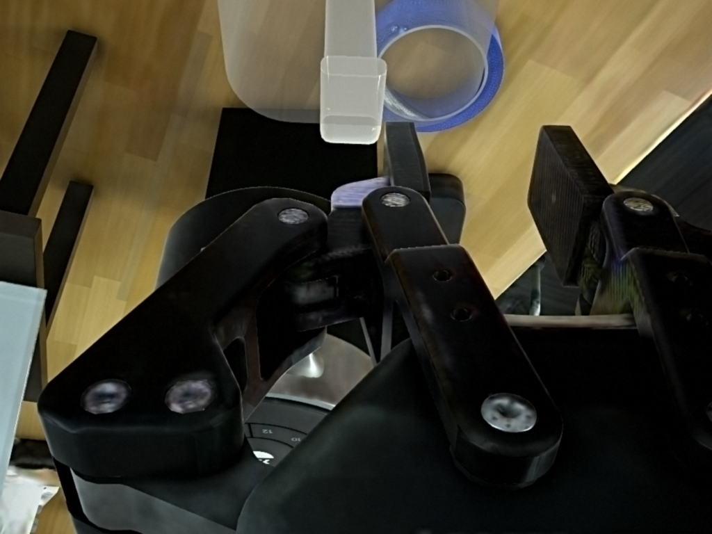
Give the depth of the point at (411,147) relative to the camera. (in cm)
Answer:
about 14.9 cm
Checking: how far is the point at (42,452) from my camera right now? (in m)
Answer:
about 1.022 m
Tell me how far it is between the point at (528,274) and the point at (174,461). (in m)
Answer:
about 1.904 m
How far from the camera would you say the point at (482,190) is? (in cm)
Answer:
about 61.9 cm
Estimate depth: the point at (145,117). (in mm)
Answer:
about 557 mm
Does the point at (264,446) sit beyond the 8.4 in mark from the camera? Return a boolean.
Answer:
true
